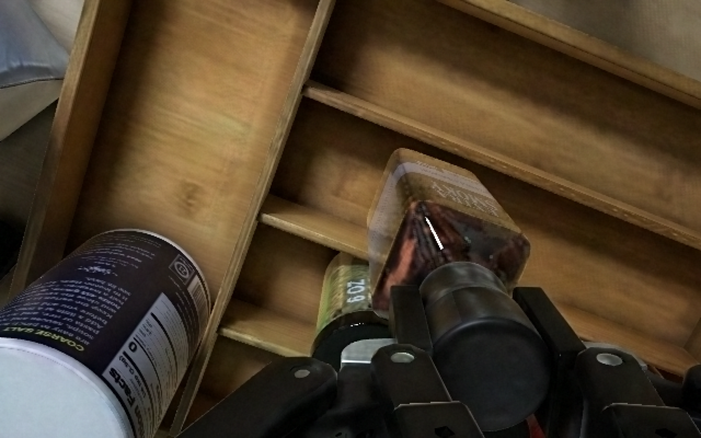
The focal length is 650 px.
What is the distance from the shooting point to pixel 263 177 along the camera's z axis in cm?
30.0

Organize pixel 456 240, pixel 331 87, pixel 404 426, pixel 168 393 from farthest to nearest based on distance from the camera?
pixel 331 87 → pixel 168 393 → pixel 456 240 → pixel 404 426

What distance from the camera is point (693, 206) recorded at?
34.9 cm

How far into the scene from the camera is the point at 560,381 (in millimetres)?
133

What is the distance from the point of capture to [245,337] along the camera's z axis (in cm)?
32.9

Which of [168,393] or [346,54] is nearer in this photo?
[168,393]

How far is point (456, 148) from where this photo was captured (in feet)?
0.99

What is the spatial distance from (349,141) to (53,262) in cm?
17.0

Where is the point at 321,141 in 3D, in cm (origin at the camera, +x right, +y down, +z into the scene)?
(-1.5, -4.0, 34.0)

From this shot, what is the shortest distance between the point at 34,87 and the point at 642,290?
1.081 feet

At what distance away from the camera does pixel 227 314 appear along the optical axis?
1.123ft

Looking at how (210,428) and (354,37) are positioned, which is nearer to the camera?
(210,428)

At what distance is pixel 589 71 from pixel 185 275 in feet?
0.76

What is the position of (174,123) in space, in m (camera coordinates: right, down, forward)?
(-0.091, -0.050, 0.337)

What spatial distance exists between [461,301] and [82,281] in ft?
0.63

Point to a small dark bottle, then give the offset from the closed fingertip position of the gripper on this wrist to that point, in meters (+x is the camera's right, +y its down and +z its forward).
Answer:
(445, 221), offset (-0.003, -0.025, 0.011)

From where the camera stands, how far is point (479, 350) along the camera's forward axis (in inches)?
5.32

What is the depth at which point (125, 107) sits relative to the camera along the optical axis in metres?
0.34
